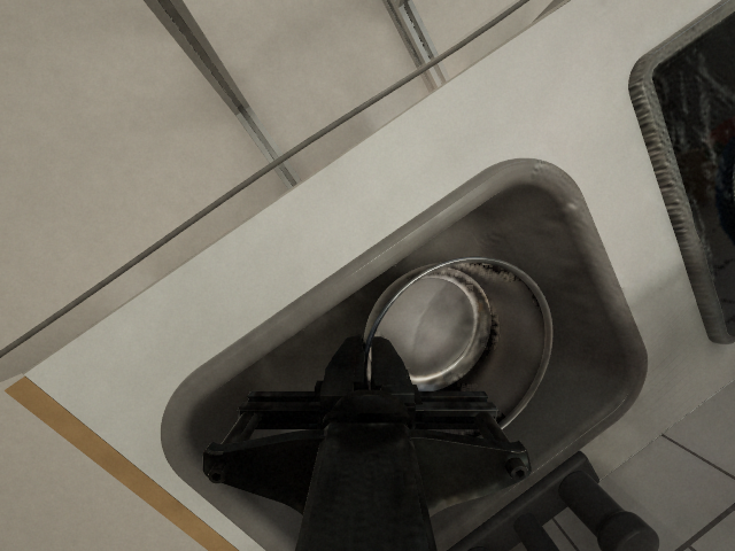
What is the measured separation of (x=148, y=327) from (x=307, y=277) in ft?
0.242

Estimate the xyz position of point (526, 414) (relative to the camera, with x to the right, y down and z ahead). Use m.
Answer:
(0.115, 0.101, 0.163)

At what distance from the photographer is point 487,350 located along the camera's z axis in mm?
171

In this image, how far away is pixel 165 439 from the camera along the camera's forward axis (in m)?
0.103

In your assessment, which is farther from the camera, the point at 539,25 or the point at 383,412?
the point at 539,25

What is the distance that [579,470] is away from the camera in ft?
0.472

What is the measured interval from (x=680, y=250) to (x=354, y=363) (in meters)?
0.207

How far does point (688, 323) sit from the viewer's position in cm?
14.7

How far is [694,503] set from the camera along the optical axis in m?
0.131

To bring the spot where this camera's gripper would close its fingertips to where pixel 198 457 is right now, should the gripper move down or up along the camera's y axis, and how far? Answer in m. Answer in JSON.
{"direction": "down", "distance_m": 0.041}

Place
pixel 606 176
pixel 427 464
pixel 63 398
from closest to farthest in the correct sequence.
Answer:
1. pixel 427 464
2. pixel 63 398
3. pixel 606 176

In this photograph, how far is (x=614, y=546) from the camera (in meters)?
0.113

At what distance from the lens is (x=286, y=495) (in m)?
0.071

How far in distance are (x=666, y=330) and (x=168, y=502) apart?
1.012 feet

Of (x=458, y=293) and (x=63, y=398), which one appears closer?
(x=63, y=398)

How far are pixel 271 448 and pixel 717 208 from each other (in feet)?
0.846

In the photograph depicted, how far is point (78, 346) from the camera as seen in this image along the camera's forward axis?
3.87 inches

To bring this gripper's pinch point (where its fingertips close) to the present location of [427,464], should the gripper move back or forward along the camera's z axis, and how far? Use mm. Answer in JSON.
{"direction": "back", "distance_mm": 64}

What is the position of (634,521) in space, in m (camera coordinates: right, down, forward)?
(0.138, 0.127, 0.116)

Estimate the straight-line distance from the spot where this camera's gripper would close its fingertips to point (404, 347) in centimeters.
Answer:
4.5

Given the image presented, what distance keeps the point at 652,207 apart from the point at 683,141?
3.4cm

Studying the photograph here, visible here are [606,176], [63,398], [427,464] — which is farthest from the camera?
[606,176]

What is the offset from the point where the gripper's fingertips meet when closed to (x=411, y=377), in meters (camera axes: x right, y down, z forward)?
(0.035, 0.031, 0.040)

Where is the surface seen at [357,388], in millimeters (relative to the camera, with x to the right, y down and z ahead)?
(-4, 44, 88)

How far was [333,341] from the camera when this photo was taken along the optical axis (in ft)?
0.559

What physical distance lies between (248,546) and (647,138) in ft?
1.029

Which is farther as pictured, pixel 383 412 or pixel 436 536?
pixel 436 536
